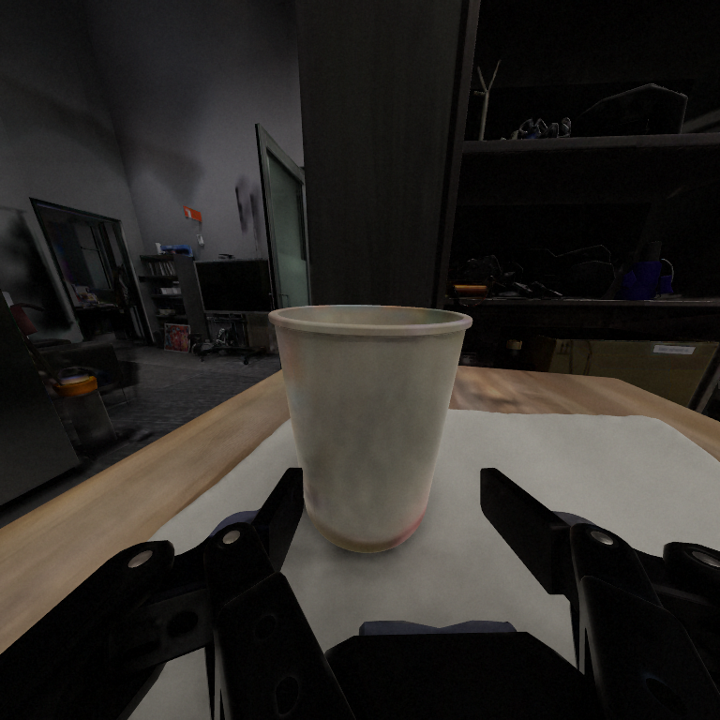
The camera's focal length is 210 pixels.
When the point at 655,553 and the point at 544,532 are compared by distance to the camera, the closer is the point at 544,532.
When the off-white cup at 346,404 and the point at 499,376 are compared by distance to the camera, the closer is the off-white cup at 346,404.
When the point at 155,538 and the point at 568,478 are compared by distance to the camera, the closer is the point at 155,538.
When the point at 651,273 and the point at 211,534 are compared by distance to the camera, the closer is the point at 211,534.
